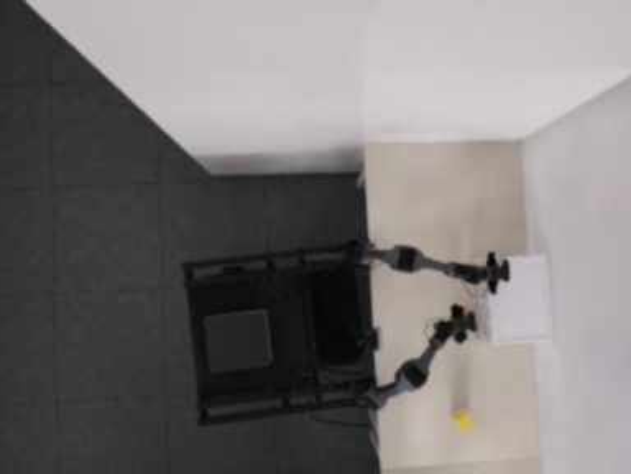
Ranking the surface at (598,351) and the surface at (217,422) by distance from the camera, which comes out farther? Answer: surface at (217,422)
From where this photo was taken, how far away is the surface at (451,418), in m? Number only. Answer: 2.45
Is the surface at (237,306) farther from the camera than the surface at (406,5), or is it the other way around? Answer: surface at (237,306)
